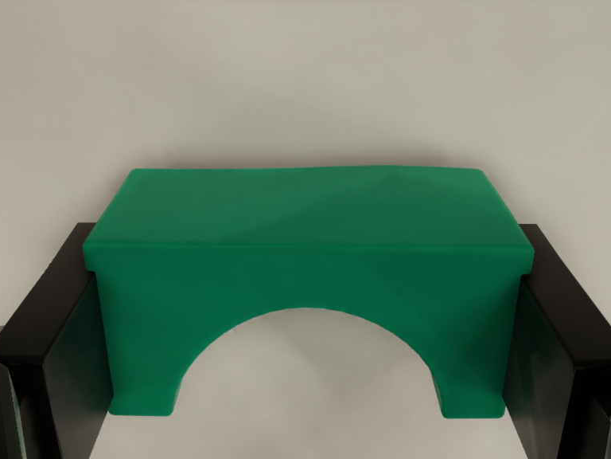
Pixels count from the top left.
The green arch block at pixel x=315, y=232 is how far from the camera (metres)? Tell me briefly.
Looks like 0.096 m.
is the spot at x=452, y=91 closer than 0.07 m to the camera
No.
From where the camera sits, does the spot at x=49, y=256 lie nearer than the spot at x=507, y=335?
No.
